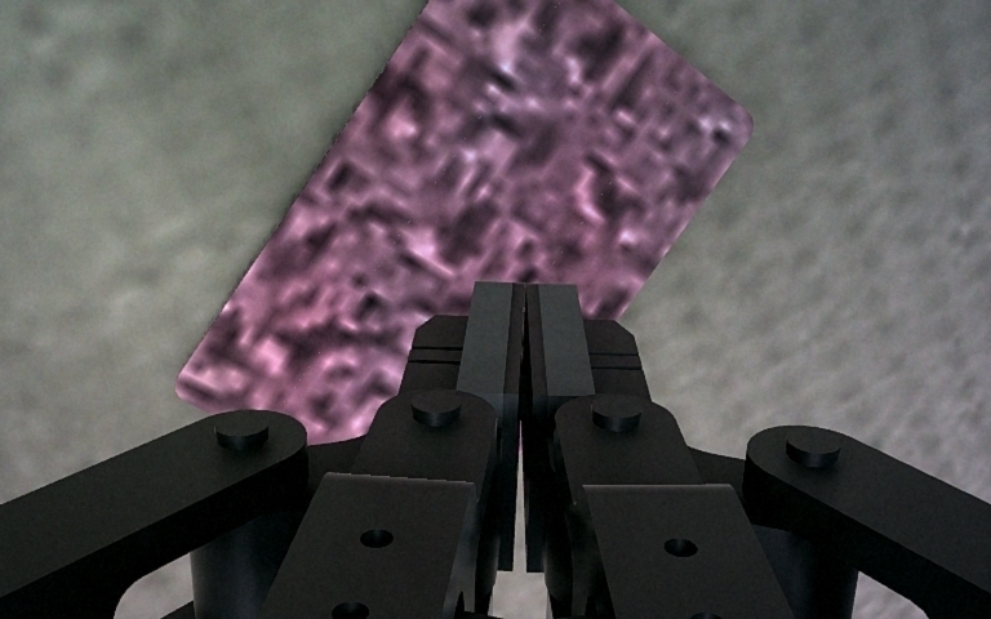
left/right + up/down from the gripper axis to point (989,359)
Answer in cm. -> The sideways and vertical offset from the gripper's axis to point (989,359) is 9.3 centimeters right and 3.1 centimeters down.
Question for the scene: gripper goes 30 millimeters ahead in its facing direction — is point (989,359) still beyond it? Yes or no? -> yes
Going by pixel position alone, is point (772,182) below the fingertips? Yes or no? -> No.
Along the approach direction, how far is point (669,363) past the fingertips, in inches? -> In the gripper's forward direction, the gap from the tips to point (669,363) measures 2.0 inches.
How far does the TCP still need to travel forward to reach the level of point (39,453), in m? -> Moving straight along its axis, the tool tip reaches the level of point (39,453) after 0.013 meters.
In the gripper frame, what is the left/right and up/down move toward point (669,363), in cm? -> Aligning the claw with point (669,363) in gripper coordinates takes 2.6 centimeters right and 2.1 centimeters down.
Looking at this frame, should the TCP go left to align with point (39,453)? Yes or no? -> yes
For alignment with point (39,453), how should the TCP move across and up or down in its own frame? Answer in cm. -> To center point (39,453) on the tool axis, the gripper moves 7.3 centimeters left and 2.1 centimeters down.
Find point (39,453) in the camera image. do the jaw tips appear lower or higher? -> The jaw tips are higher in the camera image.
